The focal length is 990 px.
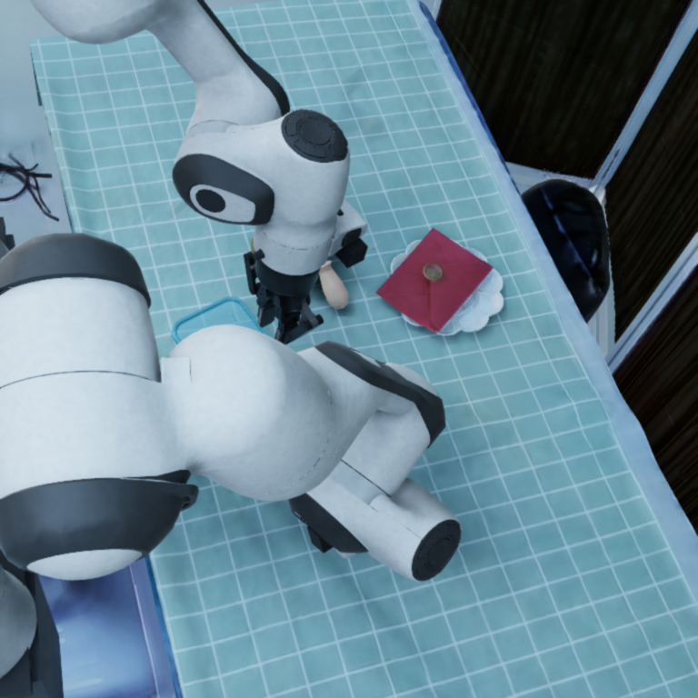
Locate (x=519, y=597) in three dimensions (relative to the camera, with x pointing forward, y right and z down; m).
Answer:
(1.270, 0.219, 0.320)

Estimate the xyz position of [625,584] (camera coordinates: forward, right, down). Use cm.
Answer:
(130.1, 36.5, 31.1)

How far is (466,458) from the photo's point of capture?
1357 mm

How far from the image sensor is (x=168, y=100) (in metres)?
1.612

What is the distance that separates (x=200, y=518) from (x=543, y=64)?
4.247 ft

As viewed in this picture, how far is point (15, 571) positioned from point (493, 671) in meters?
0.588

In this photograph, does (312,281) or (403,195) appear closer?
(312,281)

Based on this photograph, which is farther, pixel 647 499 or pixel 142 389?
pixel 647 499

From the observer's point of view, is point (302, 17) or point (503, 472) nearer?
point (503, 472)

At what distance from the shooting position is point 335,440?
2.387 ft

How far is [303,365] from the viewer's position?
26.81 inches

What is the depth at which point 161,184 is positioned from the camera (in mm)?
1521

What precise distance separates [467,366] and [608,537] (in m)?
0.308

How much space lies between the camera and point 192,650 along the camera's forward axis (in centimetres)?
116.5

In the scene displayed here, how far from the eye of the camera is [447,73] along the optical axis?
1.748 m

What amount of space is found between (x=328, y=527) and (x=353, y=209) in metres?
0.393

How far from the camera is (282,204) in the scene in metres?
1.013
